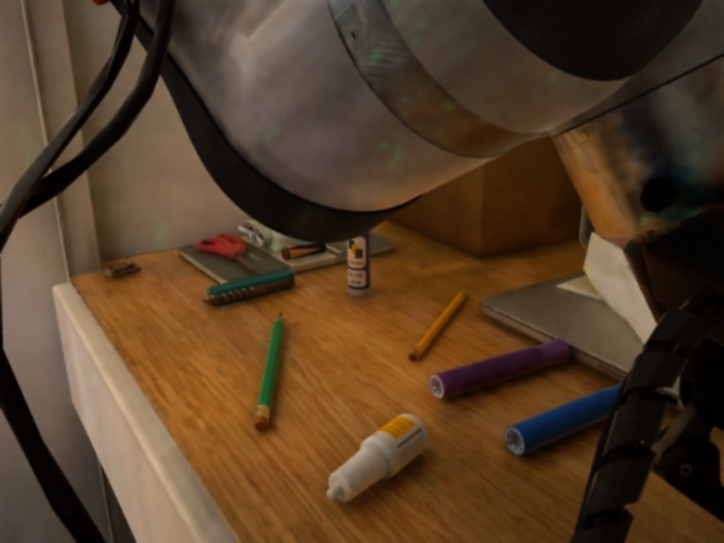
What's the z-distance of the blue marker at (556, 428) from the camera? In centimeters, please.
About 42.4cm

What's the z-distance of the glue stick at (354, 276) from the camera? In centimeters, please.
About 65.8cm

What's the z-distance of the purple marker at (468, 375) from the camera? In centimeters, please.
About 48.3cm

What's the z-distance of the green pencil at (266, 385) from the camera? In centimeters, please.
About 48.6cm

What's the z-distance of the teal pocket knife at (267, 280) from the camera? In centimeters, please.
About 66.7cm

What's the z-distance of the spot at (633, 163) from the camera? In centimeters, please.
About 24.9cm

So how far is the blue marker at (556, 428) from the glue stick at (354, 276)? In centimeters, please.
About 28.1cm

